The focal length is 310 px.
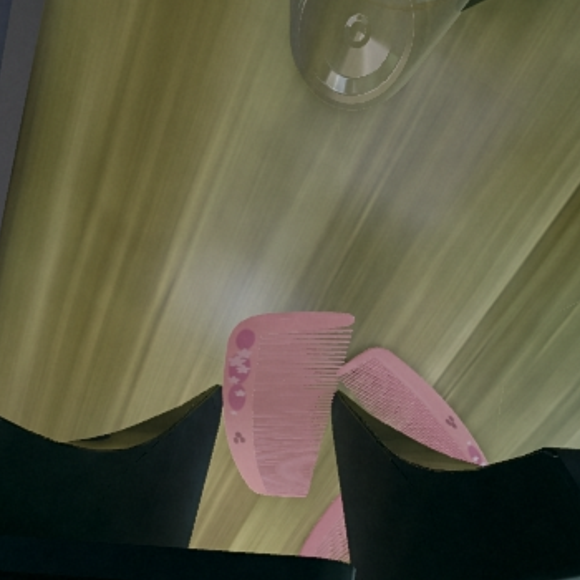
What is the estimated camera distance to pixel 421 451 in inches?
2.83

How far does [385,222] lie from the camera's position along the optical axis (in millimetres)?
242

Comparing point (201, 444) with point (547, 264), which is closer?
point (201, 444)

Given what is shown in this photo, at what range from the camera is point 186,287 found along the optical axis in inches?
9.64

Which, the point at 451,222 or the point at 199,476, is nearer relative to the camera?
the point at 199,476

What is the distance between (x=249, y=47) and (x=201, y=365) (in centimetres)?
22.0

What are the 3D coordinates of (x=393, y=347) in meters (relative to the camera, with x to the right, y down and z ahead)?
(0.083, 0.051, 0.255)

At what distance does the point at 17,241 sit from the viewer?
0.238 m

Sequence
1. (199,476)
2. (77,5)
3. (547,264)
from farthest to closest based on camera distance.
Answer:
1. (547,264)
2. (77,5)
3. (199,476)

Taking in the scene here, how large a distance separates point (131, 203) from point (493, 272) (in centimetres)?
27.2

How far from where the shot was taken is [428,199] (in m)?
0.240

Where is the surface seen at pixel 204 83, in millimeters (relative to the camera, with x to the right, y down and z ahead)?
(-57, -127, 228)

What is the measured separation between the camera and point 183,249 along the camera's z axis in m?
0.241

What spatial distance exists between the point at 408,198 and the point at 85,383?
0.299 metres

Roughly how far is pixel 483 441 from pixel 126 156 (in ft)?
1.209

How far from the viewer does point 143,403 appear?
0.258 meters

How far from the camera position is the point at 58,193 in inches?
9.21
